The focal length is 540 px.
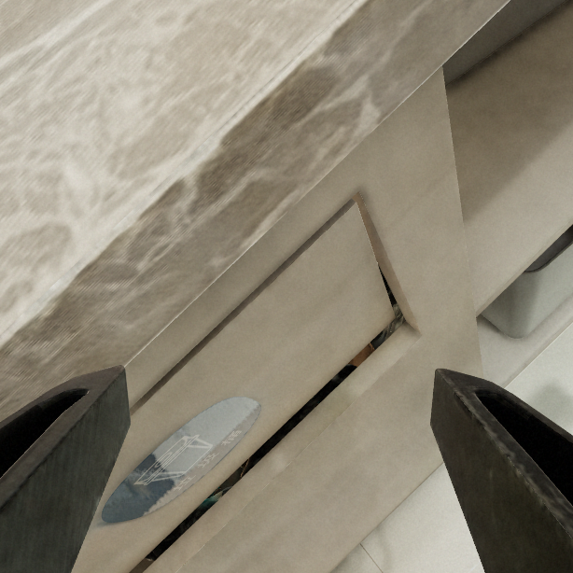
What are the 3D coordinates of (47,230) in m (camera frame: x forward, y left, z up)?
(0.121, 0.053, 0.012)

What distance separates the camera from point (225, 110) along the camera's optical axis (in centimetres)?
11.6

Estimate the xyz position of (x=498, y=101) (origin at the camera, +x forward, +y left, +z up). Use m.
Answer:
(0.579, -0.226, 0.197)

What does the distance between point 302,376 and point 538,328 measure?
642 millimetres

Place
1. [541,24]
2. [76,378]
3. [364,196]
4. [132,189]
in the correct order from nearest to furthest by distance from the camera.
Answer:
[76,378], [132,189], [364,196], [541,24]

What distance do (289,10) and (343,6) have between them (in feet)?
0.04

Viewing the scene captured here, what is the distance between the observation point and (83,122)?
0.433ft

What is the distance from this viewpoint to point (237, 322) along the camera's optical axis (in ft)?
0.75

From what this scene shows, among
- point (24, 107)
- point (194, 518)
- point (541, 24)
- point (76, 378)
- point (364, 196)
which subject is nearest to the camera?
point (76, 378)

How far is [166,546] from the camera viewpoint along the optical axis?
0.44 meters

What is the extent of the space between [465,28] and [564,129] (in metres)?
0.47

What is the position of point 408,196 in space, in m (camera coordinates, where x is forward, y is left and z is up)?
(0.250, -0.056, 0.042)

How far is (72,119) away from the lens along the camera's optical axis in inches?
5.27

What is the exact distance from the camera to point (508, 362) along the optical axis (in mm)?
856

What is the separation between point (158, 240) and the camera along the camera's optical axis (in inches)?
4.85

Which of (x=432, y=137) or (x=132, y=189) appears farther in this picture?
(x=432, y=137)

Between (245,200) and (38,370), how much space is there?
0.206 ft

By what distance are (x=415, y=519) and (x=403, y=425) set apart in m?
0.41

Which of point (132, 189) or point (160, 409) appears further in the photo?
point (160, 409)

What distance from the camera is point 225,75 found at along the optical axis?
121 mm

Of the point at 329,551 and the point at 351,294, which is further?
the point at 329,551

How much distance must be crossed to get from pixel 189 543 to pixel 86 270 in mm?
335

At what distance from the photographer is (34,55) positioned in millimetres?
151
